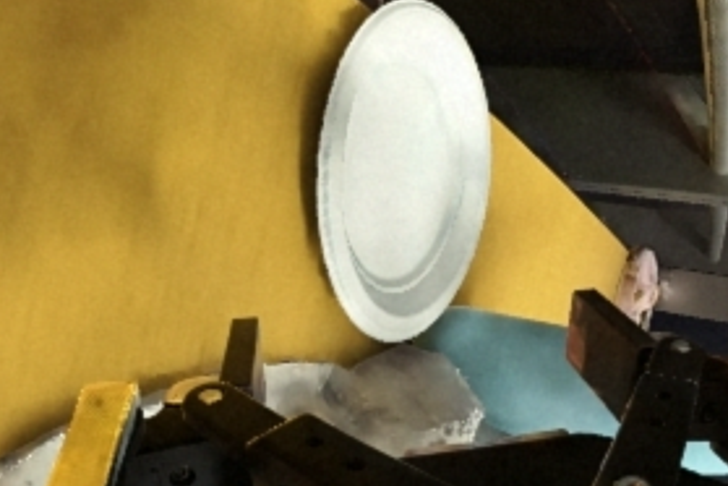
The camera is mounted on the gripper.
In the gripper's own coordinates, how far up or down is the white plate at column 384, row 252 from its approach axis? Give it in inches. 0.8 in down.
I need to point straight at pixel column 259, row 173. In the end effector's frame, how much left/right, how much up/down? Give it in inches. 1.9 in left, 1.2 in up.
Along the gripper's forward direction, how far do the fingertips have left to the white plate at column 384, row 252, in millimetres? 134 mm.
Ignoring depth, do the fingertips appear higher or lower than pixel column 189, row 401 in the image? Higher.
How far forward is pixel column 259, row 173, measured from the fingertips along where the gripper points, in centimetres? 7.0 cm.
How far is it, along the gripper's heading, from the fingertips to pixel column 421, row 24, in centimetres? 14.0 cm.
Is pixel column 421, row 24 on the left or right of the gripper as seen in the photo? Right.
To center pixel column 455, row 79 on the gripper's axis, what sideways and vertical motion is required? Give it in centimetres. 5.8 cm right, 6.5 cm up.
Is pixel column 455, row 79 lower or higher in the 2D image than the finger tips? Higher.
